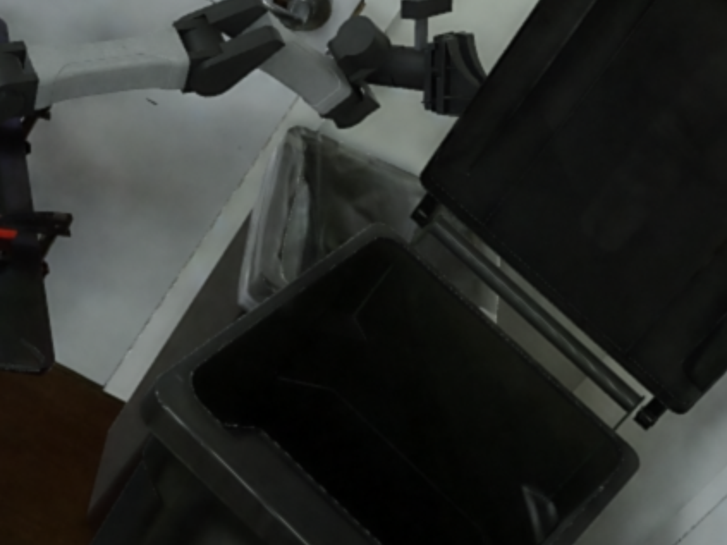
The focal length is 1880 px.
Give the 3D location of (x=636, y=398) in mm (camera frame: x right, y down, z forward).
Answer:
(353, 161, 2476)

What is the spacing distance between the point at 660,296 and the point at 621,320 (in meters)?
0.070

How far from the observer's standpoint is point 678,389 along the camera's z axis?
2442 mm

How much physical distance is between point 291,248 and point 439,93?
1.953 ft

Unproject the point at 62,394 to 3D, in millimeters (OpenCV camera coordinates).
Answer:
(-516, 209, 3226)

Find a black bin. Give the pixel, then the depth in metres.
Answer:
(334, 420), 2.672 metres

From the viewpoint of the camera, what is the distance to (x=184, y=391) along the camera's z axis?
7.001ft

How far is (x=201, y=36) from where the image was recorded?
2.311 meters

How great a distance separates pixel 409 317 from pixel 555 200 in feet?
0.878

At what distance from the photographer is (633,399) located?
247.4cm

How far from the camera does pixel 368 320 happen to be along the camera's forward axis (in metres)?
2.576

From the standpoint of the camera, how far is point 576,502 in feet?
8.162

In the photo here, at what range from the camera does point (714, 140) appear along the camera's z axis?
2.253 meters

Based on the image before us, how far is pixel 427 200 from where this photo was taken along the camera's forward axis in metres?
2.535
